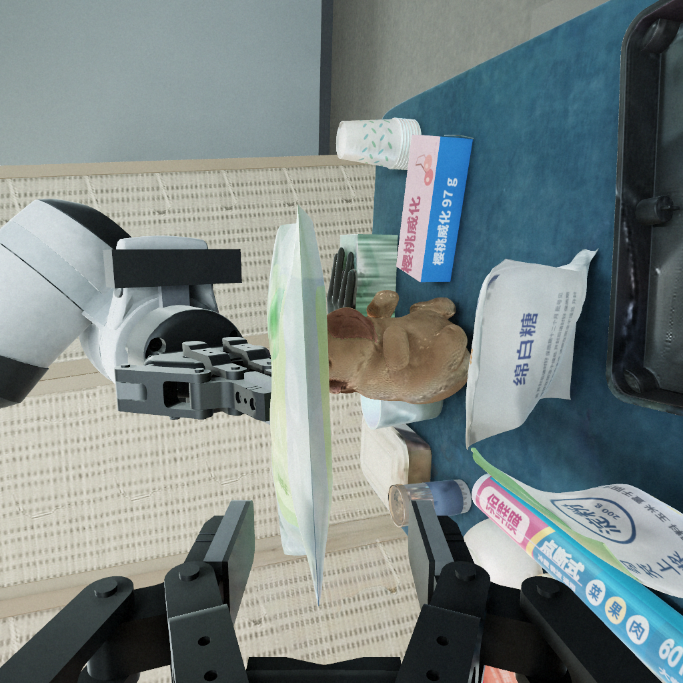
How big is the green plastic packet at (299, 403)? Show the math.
Actual size ≈ 13.8 cm
Edge pixels: (293, 223), (305, 554)
Size in pixels = √((305 − 293)² + (554 − 223)²) = 331 px
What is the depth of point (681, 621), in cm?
37.4
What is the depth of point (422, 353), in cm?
61.9
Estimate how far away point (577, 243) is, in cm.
48.4
